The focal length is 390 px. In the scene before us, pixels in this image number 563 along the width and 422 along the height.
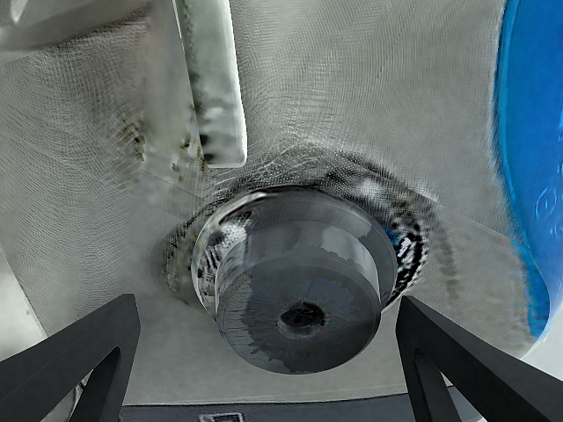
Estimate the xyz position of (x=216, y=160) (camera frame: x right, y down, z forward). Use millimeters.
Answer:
(-15, -12, 92)

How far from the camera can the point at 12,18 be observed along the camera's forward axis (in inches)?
4.41

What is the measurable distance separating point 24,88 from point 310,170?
88mm

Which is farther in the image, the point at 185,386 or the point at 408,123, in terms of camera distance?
the point at 185,386

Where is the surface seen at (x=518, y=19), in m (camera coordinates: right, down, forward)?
(0.055, -0.044, 0.090)

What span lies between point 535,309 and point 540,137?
0.203 feet

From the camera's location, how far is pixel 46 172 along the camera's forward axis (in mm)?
125

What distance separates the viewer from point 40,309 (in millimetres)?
148

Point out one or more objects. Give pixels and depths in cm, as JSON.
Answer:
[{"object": "dark grey dial", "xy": [265, 301], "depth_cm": 10.3}]

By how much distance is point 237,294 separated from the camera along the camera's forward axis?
102 millimetres

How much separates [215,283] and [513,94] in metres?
0.095

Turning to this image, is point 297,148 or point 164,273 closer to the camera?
point 297,148

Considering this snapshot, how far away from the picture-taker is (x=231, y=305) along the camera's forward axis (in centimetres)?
10.4

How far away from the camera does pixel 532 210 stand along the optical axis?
0.376ft

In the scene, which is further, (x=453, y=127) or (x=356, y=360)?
(x=356, y=360)

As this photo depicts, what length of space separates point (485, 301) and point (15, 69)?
16.5 centimetres

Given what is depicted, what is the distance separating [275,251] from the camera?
0.331 ft

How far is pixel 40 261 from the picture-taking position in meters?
0.139
